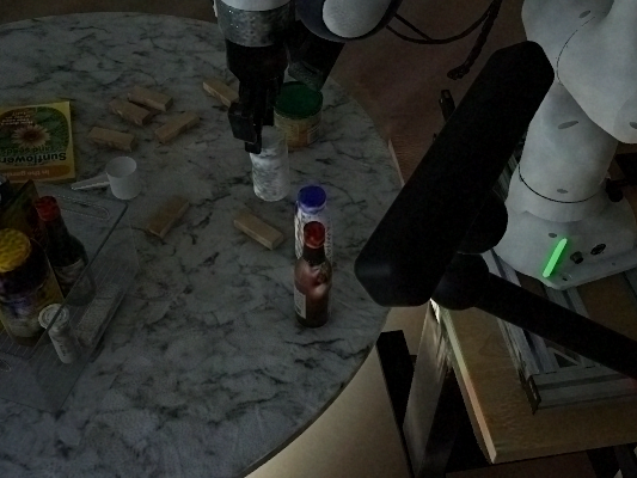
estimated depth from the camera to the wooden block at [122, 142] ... 123.4cm
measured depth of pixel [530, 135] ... 96.2cm
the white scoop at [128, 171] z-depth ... 118.9cm
